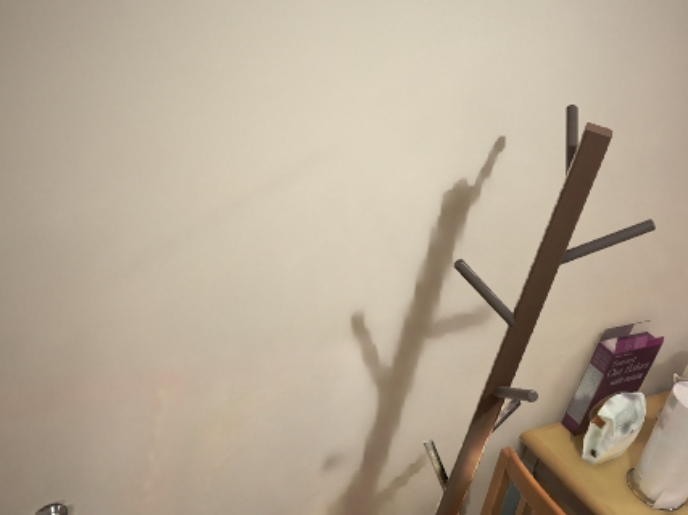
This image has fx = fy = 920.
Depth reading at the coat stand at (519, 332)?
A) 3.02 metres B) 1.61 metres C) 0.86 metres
B)
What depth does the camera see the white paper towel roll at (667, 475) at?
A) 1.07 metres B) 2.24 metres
B)
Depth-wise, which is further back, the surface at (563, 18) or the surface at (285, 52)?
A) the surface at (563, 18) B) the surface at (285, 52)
A)
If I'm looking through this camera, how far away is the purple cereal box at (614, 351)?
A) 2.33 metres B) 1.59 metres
A)
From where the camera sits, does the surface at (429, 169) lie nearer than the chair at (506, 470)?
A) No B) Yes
B)
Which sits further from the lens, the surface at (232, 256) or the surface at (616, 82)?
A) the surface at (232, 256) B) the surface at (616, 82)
B)
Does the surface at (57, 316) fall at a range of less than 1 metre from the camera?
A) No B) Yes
A)
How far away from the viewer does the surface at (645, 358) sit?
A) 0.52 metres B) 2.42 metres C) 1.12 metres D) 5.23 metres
B)
